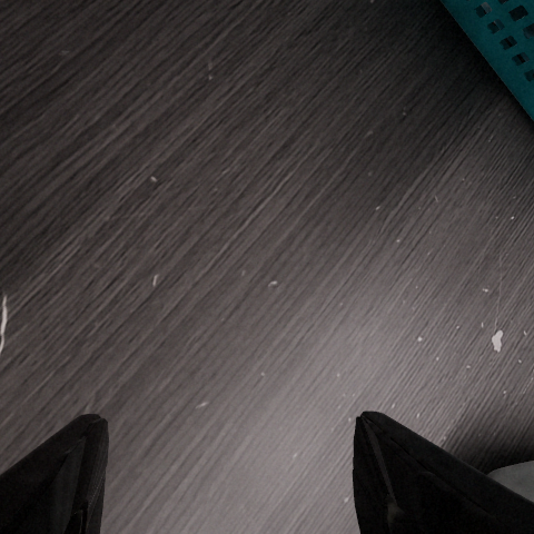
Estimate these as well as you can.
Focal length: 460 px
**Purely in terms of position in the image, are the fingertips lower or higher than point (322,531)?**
higher

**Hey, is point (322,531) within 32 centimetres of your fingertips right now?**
yes

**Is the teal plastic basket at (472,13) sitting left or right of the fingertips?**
right

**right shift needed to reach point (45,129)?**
no

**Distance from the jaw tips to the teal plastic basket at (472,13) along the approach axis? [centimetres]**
19.6 centimetres

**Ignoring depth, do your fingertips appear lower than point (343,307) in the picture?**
yes

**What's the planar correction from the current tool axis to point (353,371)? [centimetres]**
6.5 centimetres to the right and 6.2 centimetres down

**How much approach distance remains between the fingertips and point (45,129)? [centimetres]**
12.5 centimetres

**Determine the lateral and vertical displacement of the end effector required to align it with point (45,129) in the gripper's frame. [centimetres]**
7.0 centimetres to the left and 4.7 centimetres up

